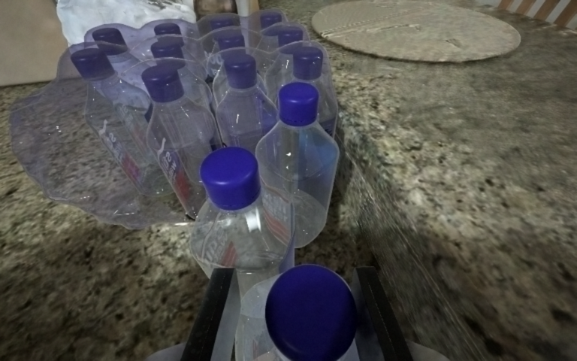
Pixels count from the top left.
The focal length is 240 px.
The estimated depth of point x=49, y=240 from the camera is 28.9 centimeters.
Measured from the camera, the closer of the placemat located at x=351, y=25 and point x=291, y=335 is point x=291, y=335.
The distance separating point x=430, y=50 and the placemat located at x=351, y=25 is roughly 16.2 centimeters.
From the lens, point x=430, y=50 is about 36.3 centimeters away.
